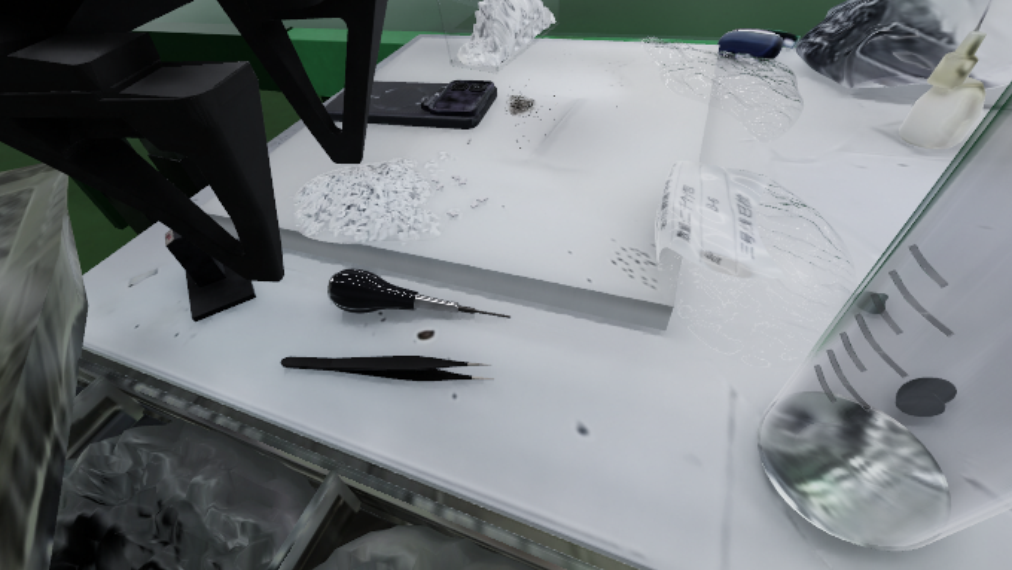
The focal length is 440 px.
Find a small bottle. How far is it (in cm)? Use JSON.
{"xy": [927, 115], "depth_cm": 34.7}
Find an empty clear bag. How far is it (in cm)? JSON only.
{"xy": [755, 98], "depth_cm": 39.4}
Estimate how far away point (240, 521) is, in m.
0.138
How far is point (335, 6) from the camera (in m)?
0.167
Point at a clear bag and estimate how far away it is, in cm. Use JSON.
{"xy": [768, 286], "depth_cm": 23.2}
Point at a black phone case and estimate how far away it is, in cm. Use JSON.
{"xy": [448, 112], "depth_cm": 40.2}
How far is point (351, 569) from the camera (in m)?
0.125
